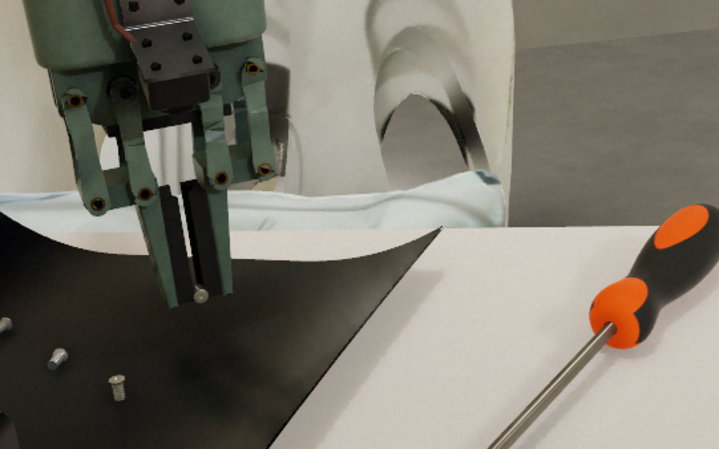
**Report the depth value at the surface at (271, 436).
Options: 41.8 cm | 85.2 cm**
41.8 cm

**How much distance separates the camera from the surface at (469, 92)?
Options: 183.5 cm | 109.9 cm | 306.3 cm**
109.9 cm

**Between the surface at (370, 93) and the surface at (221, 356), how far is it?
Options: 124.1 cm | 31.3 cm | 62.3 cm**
62.3 cm

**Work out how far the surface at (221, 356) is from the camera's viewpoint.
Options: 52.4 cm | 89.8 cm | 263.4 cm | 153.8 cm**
52.4 cm

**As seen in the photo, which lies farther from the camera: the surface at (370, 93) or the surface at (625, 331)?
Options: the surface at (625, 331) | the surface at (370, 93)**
the surface at (370, 93)

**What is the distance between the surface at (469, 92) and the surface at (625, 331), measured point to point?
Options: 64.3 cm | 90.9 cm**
64.3 cm

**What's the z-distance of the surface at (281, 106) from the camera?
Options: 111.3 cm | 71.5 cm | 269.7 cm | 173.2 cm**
111.3 cm

